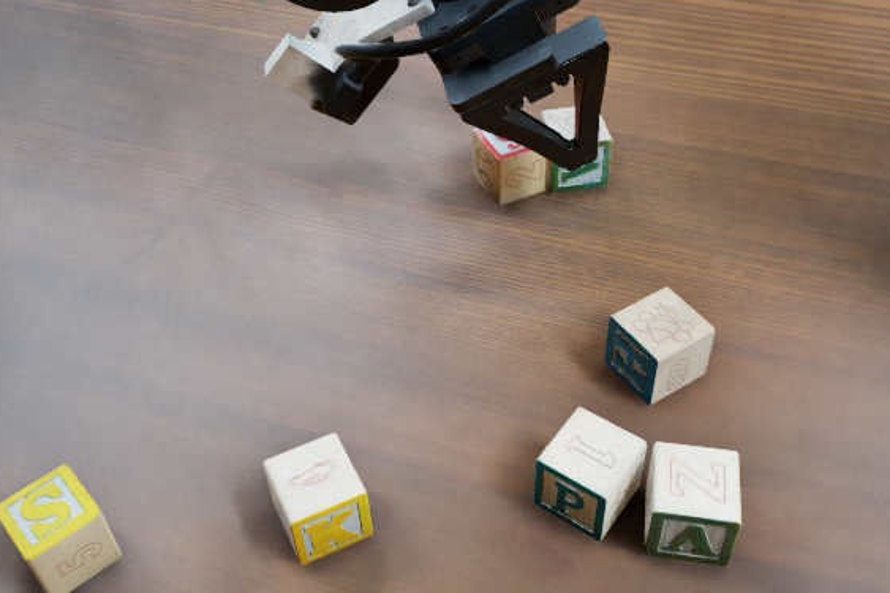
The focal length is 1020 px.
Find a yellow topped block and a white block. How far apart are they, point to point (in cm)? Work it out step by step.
Yellow topped block: at (75, 533), depth: about 36.3 cm
White block: at (599, 465), depth: about 36.7 cm
Gap in the image plane: about 18.9 cm
Depth gap = 36.7 - 36.3 = 0.4 cm
Distance = sqrt(gap in the image plane^2 + depth gap^2) = sqrt(18.9^2 + 0.4^2) = 18.9 cm
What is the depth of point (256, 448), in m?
0.419
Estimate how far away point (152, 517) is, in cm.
39.9
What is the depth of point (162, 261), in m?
0.502
